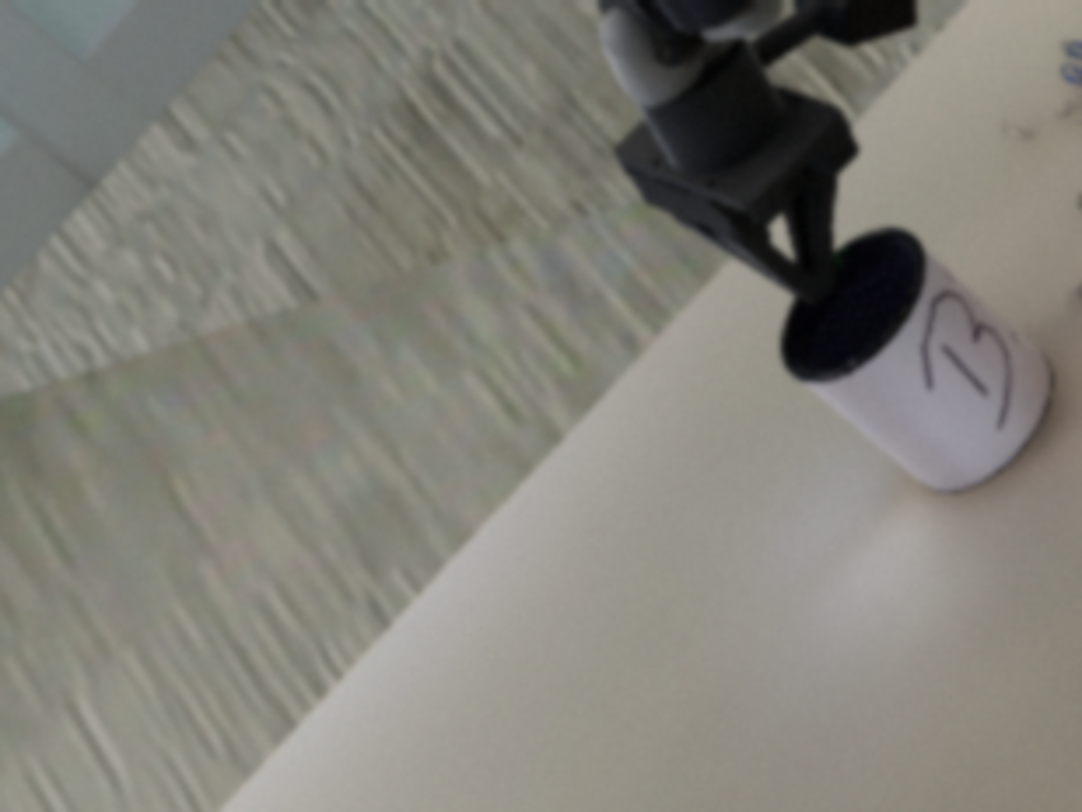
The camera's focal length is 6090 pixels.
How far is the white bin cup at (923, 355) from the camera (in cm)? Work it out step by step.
Physical span ~ 8.2 cm
Endpoints: (857, 429), (977, 297)
Apparent span = sqrt((977 - 857)**2 + (429 - 297)**2) = 178 px
Depth = focal length * physical span / apparent span = 6090 * 8.2 / 178 = 280.6 cm
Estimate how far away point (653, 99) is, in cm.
268.7
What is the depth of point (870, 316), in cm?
285.4
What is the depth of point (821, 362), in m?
2.84
